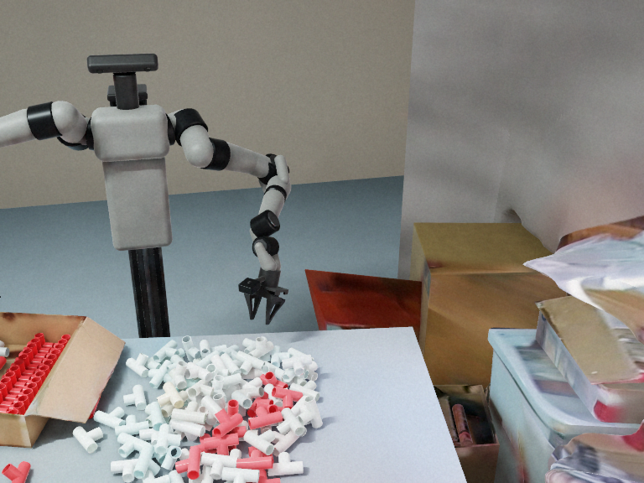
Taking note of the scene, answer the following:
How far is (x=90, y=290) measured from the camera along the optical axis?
3.363 metres

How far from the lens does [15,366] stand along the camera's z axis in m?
1.660

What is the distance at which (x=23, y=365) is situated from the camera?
5.486 ft

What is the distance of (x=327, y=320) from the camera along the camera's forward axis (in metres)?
2.385

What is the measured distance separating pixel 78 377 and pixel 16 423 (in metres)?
0.174

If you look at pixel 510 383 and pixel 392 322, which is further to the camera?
pixel 392 322

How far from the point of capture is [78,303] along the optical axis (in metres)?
3.243

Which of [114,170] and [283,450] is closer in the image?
[283,450]

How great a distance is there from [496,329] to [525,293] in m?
0.191

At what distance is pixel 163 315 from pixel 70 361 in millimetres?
615

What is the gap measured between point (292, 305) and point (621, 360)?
1.795 meters

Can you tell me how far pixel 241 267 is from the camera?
11.817 feet

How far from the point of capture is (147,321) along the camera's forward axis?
7.287ft

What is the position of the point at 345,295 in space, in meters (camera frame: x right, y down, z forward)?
(0.084, 0.190, 2.368)

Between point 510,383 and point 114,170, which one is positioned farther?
point 510,383

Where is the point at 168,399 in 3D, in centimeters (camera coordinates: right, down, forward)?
(-34.7, 35.8, 152.9)

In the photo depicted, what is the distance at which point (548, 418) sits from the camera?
177.3cm
